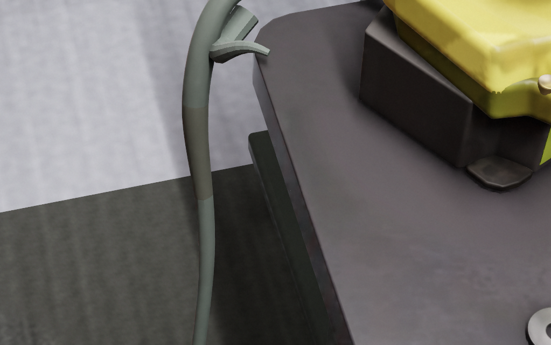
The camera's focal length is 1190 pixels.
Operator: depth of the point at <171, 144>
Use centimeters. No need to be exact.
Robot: Roughly 156 cm from the viewpoint.
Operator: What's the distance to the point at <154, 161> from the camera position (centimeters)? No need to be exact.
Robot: Roughly 155 cm from the viewpoint.
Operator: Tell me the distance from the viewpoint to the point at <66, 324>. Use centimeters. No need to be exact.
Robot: Looks like 139 cm.
